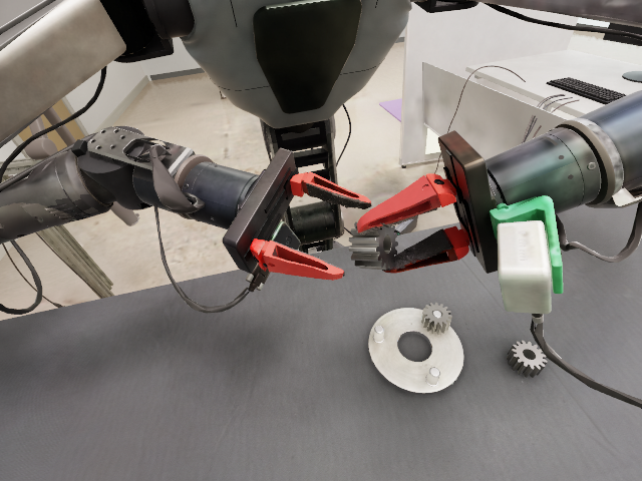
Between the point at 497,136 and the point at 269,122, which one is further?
the point at 497,136

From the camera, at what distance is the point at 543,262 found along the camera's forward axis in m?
0.160

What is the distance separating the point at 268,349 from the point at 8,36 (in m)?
0.484

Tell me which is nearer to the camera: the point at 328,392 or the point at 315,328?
the point at 328,392

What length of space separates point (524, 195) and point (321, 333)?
0.375 m

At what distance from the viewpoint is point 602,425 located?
373 millimetres

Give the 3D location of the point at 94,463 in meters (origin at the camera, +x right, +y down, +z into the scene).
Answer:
(-0.290, 0.287, 0.394)

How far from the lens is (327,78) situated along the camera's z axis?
0.551 metres

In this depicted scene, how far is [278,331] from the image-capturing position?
0.513m

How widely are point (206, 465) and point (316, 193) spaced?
363 millimetres

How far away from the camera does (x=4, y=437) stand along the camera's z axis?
0.428 meters

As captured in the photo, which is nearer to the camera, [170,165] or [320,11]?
[170,165]

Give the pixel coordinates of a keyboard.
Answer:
(578, 86)

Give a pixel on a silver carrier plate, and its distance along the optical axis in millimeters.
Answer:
(388, 333), 482 millimeters

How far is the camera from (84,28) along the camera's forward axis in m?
0.357

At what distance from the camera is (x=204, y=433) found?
40.8 cm

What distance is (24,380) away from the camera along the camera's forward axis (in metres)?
0.490

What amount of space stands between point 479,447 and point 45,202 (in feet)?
1.737

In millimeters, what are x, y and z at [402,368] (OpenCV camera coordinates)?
(117, 183, 439)

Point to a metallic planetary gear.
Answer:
(427, 322)
